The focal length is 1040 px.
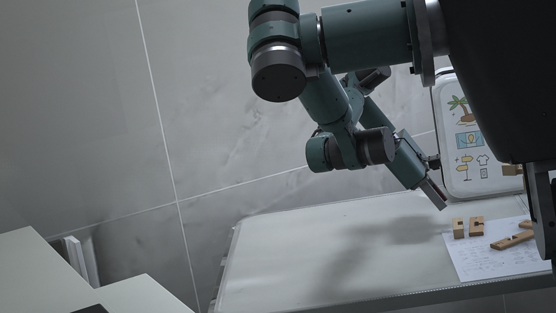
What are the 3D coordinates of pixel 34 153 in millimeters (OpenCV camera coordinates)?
(-500, -7, 2127)

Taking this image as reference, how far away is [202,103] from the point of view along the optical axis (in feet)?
7.431

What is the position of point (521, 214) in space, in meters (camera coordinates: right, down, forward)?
(0.480, 0.115, 2.036)

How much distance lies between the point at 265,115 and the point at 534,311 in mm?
958

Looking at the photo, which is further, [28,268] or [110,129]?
[110,129]

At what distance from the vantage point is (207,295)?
233.7 cm

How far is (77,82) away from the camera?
2144 millimetres

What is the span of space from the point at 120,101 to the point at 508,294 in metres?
1.166

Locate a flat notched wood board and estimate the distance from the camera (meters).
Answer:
(525, 236), 1.884 meters

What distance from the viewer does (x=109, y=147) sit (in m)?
2.191

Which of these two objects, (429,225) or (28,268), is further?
(429,225)

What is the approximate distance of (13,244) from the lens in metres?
2.026

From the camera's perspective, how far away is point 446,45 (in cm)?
137.3

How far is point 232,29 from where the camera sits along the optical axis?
227.0cm

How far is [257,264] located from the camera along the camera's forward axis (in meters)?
2.024

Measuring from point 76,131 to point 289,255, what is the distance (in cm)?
52.0

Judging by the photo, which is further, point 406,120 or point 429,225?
point 406,120

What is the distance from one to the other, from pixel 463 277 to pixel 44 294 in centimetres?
70.3
